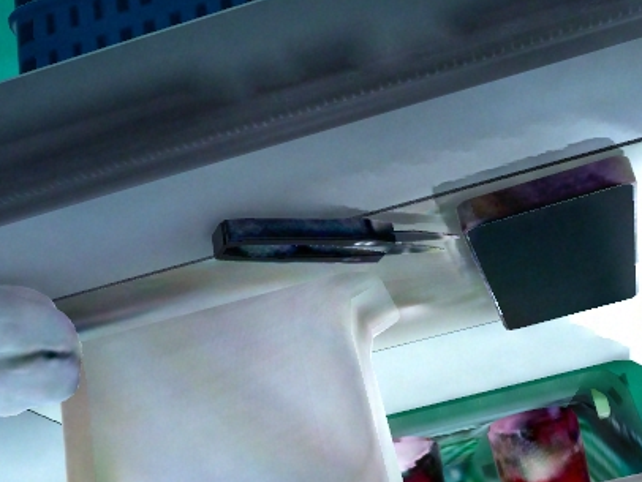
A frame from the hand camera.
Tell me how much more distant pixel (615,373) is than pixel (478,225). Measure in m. 0.276 m.
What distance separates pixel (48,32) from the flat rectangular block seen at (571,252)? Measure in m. 0.756 m.
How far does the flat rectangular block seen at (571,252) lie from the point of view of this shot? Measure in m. 0.455 m.
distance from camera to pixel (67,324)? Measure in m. 0.424 m.
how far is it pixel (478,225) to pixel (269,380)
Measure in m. 0.123 m.
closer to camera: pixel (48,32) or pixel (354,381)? Pixel (354,381).
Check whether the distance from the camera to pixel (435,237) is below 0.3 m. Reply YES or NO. NO.
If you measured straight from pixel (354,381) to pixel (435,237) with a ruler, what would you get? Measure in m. 0.079 m.
